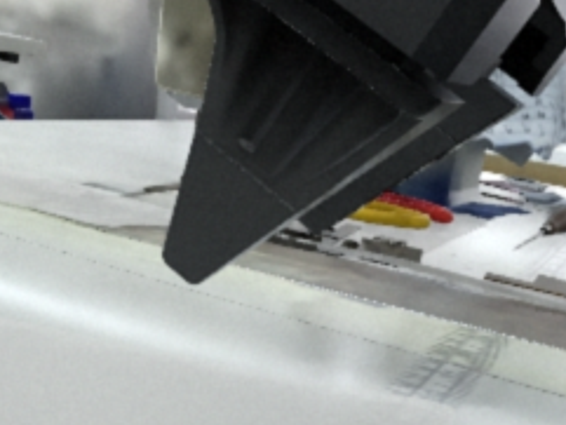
Q: Where along the depth axis is the point at (470, 90), counting from the camera, in millimeters?
A: 269 mm.
Q: Where along the depth axis is the point at (454, 390), counting from the camera, in millimeters?
A: 279 mm.
Q: Where along the depth axis is the point at (48, 273), counting from the camera, in millimeters?
A: 338 mm.
Q: Where along the depth axis is the point at (29, 285), counting from the camera, in millimeters?
A: 319 mm.
Q: Where along the depth axis is the point at (409, 181), counting from the camera, in millimeters?
A: 689 mm.
Q: Where along the depth axis is the point at (421, 329), counting from the camera, in millimeters?
A: 340 mm.
Q: Taking depth into account, what's the distance between the point at (454, 390) and the point at (308, 76), in millimeters?
A: 142 mm.
Q: Find the depth of the point at (308, 76). Use millimeters.
A: 175 mm.
